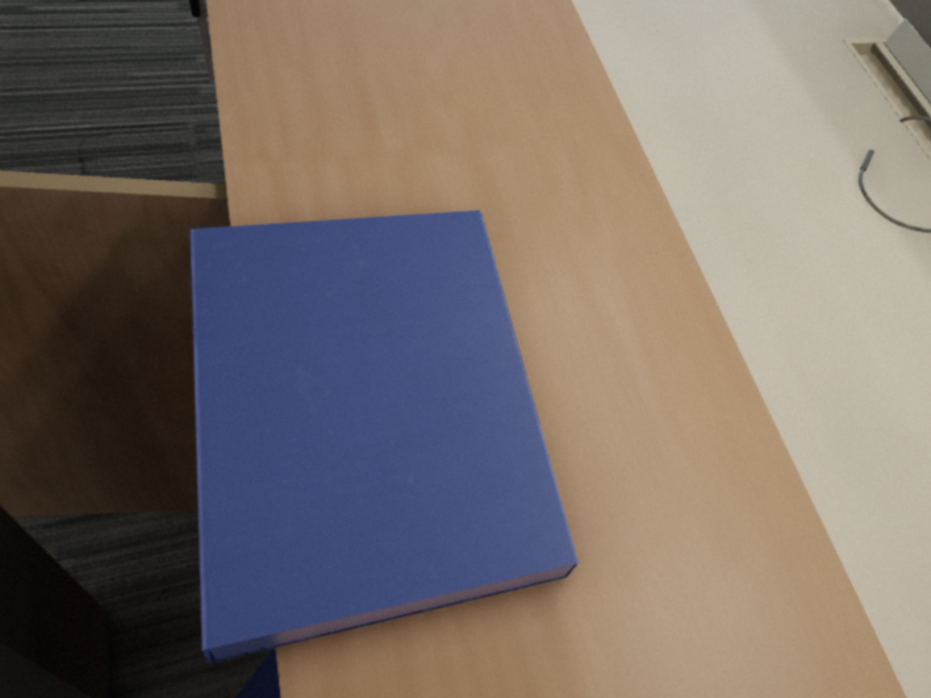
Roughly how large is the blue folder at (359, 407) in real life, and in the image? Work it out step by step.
Real span ≈ 23.5 cm
Endpoints: (196, 447), (524, 368)
Apparent span = √((524 − 196)² + (447 − 368)²) = 337 px
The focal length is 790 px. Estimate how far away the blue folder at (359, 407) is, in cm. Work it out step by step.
Distance = focal length × real span ÷ apparent span = 790 × 23.5 ÷ 337 = 55.1 cm
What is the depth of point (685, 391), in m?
0.681
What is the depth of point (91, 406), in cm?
100.1
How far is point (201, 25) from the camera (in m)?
1.042
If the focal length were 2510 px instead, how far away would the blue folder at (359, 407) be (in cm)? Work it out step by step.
Distance = focal length × real span ÷ apparent span = 2510 × 23.5 ÷ 337 = 175.0 cm
